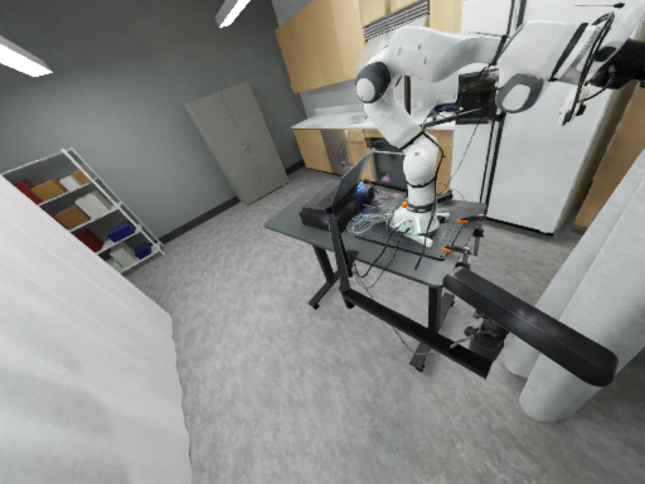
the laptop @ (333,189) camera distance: 142.2 cm
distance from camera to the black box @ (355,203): 131.9 cm
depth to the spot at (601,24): 115.0 cm
